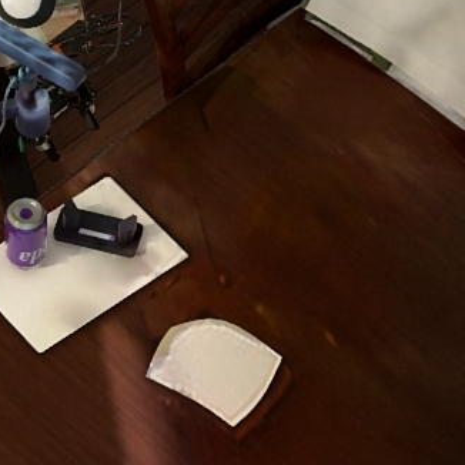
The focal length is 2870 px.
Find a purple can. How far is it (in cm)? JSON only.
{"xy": [32, 233], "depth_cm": 442.5}
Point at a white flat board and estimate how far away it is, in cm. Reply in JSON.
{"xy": [23, 301], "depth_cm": 448.3}
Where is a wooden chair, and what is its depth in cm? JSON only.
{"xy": [176, 46], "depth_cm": 469.3}
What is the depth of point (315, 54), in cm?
476.3
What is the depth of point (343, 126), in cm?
467.4
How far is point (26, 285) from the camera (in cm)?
450.0
